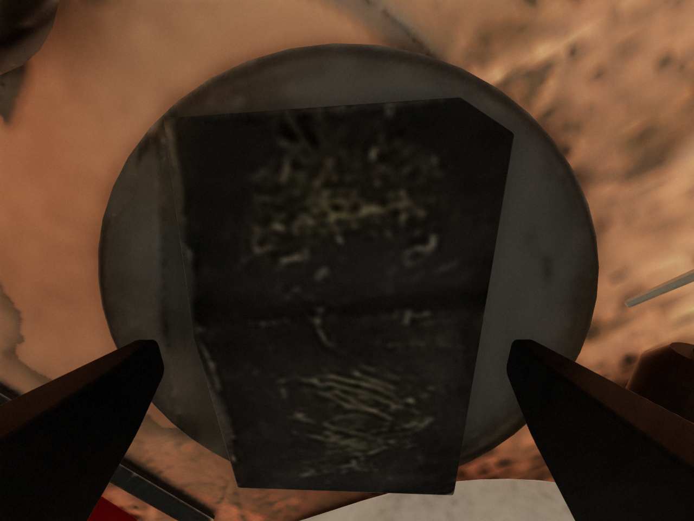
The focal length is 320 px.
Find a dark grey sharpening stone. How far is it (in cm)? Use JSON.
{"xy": [354, 391], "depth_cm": 8.3}
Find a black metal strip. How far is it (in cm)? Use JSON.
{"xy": [127, 475], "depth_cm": 12.5}
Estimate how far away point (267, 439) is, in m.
0.090
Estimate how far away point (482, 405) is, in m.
0.099
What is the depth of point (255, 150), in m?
0.061
